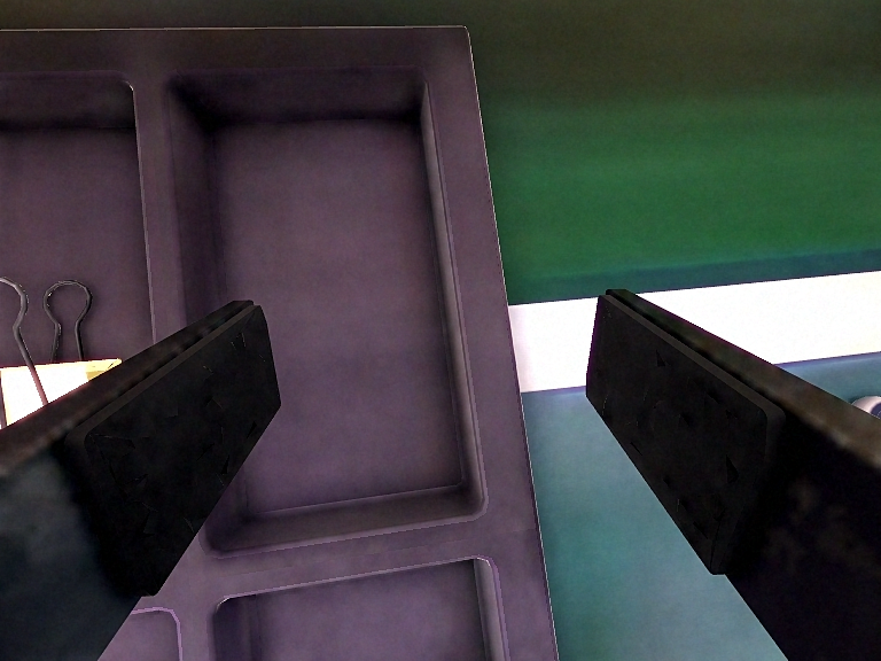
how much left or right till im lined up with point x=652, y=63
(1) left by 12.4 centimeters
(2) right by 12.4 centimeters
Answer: 2
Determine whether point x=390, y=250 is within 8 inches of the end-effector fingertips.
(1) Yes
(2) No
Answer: 1
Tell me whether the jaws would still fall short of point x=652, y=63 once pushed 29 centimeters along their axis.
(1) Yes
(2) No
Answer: 2
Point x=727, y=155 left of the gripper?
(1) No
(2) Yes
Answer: 1
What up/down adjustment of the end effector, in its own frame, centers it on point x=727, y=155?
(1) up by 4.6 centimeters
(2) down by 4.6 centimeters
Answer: 1
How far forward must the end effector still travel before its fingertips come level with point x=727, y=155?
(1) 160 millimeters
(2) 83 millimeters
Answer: 1
